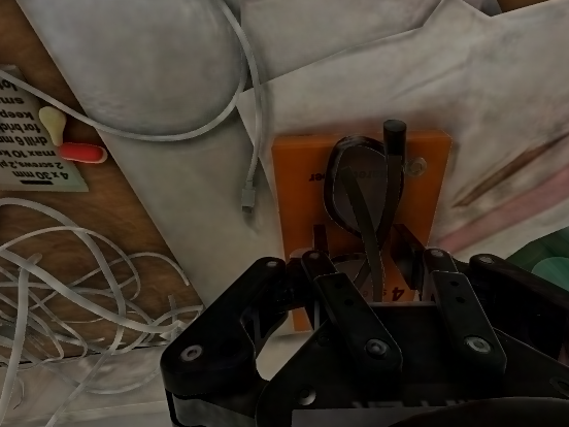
the sunglasses at pixel x=369, y=171 vs the ear plug at pixel x=52, y=115, which is further away
Reply in plain English. Looks like the ear plug.
Estimate the distance from the camera to the spot at x=27, y=274. I need it in mm. Reply in plain English. Close to 203 millimetres.
How far is the spot at x=383, y=379 from me, looking through this camera, in mm? Reply in plain English. 64 millimetres, roughly.
Is the gap between the camera and the spot at x=77, y=355 smaller than 150 millimetres? Return a boolean. False
